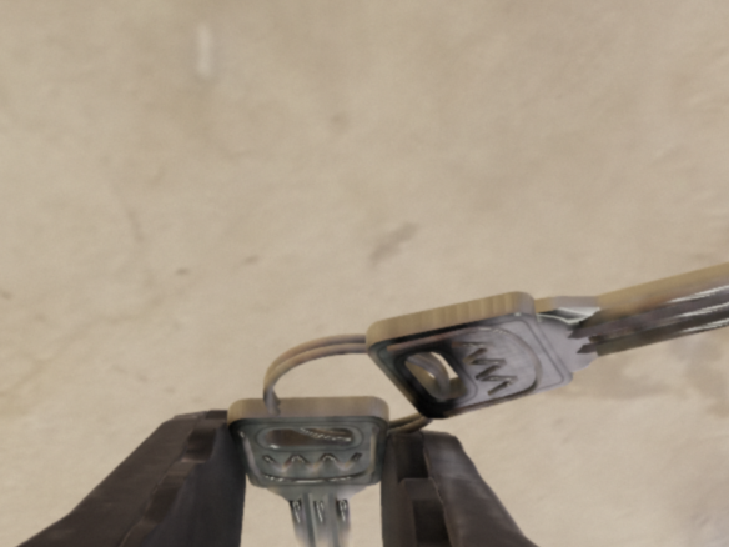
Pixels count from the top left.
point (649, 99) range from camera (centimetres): 23.7
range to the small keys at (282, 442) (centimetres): 14.5
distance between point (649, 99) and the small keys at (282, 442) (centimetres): 12.2
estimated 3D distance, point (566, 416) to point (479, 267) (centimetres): 5.1
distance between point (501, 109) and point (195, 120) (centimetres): 5.4
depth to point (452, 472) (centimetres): 12.9
